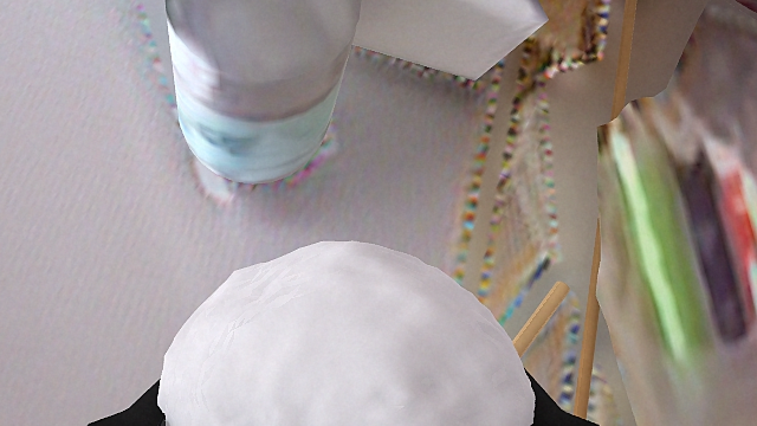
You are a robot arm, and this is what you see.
### Teleop check — nudging the hand 0.04 meters forward, would it still be short of the thin wooden stick at pixel <547, 308>?
Options: No | Yes
Yes

### Q: lateral offset of the thin wooden stick at pixel <547, 308> from the end effector's fingertips.
Options: left by 0.056 meters | right by 0.056 meters
right by 0.056 meters

